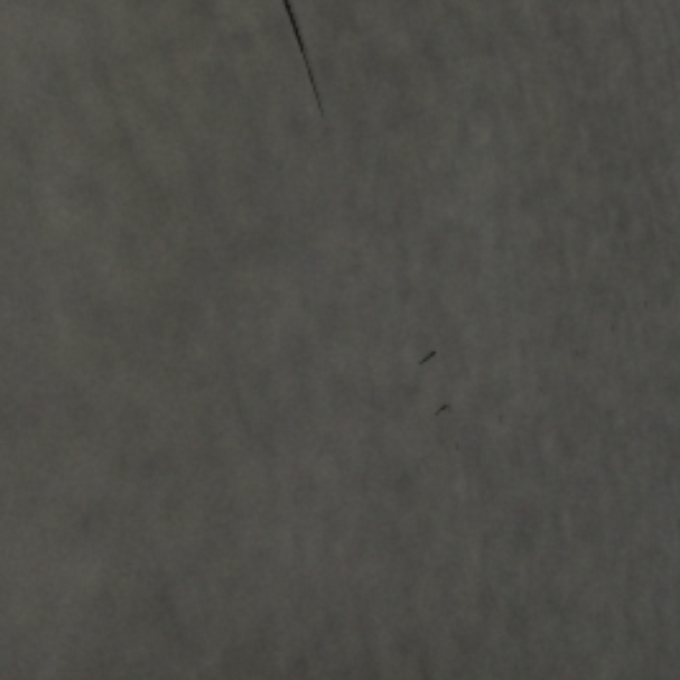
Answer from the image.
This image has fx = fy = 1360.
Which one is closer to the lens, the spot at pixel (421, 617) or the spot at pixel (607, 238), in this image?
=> the spot at pixel (421, 617)
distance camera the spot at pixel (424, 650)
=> 3.8 inches
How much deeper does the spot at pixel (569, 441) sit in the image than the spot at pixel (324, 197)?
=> 0.8 inches
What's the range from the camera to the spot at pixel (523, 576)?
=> 4.3 inches
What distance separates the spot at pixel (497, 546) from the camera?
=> 4.2 inches
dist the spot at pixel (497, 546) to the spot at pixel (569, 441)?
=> 0.6 inches
